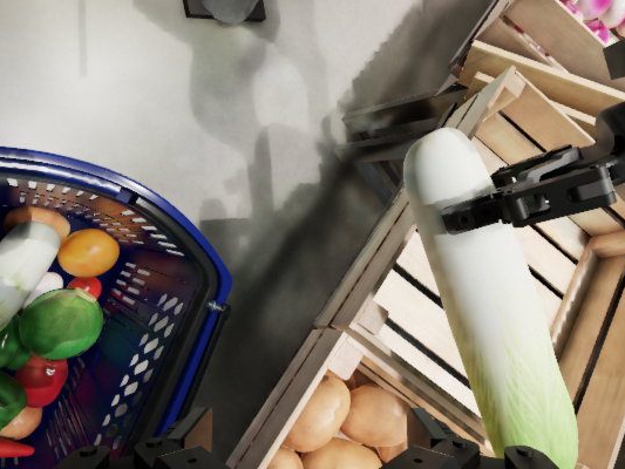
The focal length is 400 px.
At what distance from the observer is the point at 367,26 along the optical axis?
1.058 m

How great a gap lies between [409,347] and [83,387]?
0.485 metres

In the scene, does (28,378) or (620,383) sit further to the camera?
(28,378)

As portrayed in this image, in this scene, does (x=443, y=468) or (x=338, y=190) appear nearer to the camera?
(x=443, y=468)

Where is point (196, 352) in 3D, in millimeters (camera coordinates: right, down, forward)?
(-137, 139, 470)

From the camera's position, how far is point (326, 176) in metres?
1.016

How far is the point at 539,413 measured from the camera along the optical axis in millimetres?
314

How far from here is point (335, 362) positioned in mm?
404

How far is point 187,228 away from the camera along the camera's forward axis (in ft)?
1.470

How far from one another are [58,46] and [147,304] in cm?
45.9

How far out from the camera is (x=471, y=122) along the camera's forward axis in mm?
534

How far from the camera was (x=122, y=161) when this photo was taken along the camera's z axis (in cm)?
73.1

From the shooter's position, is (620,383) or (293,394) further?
(620,383)

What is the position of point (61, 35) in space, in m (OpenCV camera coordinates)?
(-0.415, -0.329, 0.661)

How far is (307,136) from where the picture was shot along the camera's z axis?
0.972 meters

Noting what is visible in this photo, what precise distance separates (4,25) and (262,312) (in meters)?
0.696

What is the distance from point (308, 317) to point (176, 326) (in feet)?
1.841
